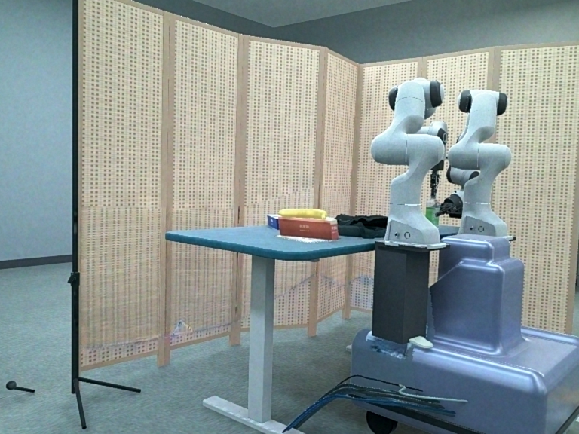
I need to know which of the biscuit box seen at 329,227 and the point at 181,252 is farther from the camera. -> point at 181,252
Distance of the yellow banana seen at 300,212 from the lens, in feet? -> 6.7
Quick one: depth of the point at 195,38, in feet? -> 9.1
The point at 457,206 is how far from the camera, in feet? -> 8.5
